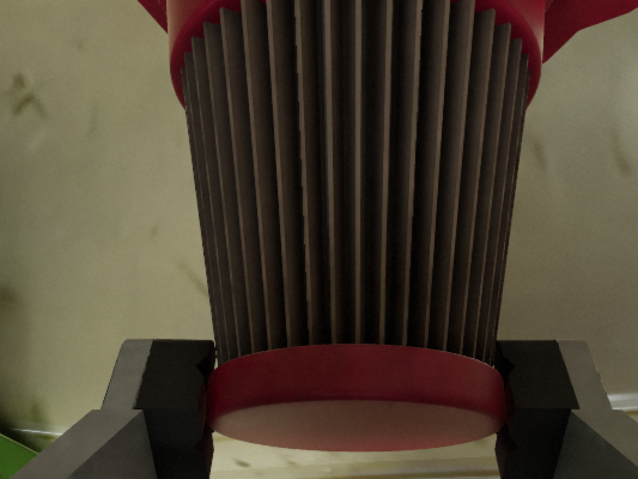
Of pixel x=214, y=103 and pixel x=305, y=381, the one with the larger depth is pixel x=214, y=103.
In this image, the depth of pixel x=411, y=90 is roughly 11.8 centimetres.
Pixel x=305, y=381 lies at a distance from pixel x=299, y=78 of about 4.5 centimetres.
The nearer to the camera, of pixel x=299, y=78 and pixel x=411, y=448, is pixel x=299, y=78.
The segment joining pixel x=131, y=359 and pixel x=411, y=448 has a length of 5.3 centimetres.
